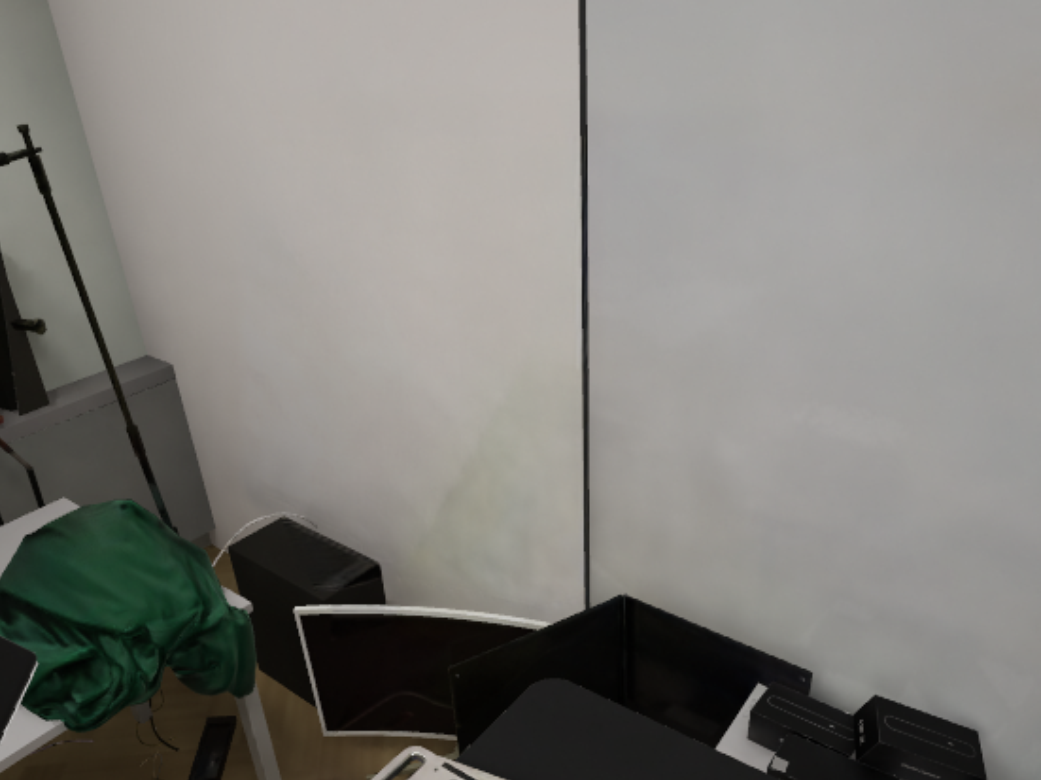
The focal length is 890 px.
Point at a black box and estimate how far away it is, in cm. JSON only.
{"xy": [767, 718], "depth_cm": 167.8}
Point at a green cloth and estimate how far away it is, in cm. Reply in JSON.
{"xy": [84, 616], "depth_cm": 172.3}
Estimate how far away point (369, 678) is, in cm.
232.4
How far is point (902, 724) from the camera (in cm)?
156.9
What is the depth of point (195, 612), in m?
1.789
